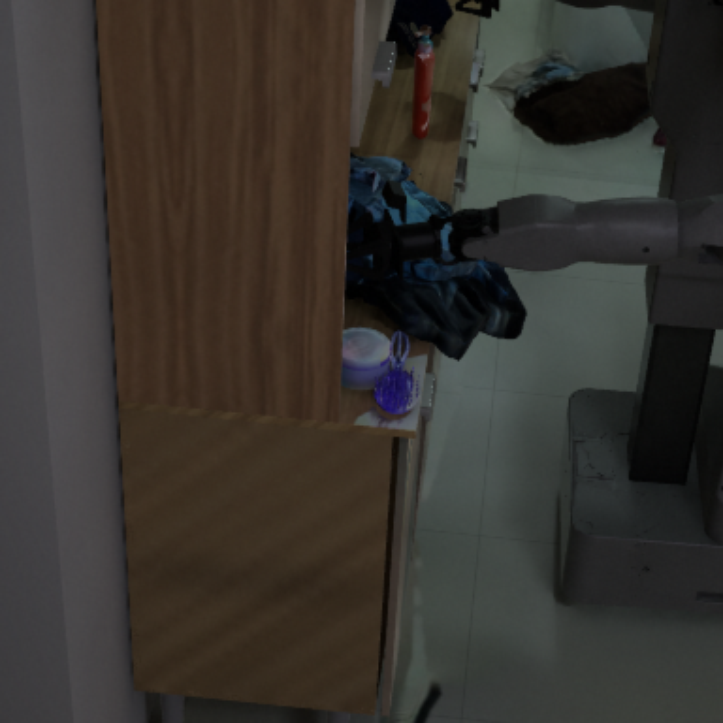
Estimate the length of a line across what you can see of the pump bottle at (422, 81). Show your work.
Real size ≈ 23.4 cm
Edge pixels: (421, 138), (425, 24)
Size in pixels = √((425 − 421)² + (138 − 24)²) = 114 px
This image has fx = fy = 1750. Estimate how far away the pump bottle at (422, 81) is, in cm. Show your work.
Depth = focal length × real size / size in pixels = 1750 × 23.4 / 114 = 359.2 cm
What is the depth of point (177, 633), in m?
3.068
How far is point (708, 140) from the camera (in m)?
3.173
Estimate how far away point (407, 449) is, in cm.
279.5
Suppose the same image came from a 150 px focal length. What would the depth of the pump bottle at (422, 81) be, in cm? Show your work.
Depth = focal length × real size / size in pixels = 150 × 23.4 / 114 = 30.8 cm
